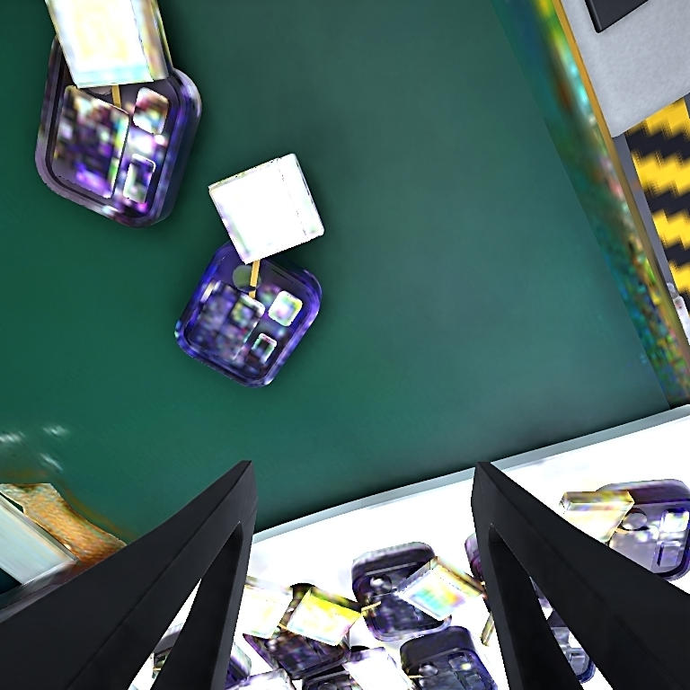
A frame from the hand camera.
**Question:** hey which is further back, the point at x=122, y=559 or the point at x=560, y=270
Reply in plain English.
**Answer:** The point at x=560, y=270 sits farther back.

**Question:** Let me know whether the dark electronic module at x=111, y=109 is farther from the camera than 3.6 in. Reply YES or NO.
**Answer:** YES

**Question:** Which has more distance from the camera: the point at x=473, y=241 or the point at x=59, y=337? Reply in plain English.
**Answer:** the point at x=59, y=337

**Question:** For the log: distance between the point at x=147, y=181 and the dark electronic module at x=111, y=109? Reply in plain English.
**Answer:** I get 0.8 in.

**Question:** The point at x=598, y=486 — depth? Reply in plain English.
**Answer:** It's roughly 7.5 in from the lens.

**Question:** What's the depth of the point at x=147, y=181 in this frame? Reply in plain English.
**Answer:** Approximately 5.5 in.

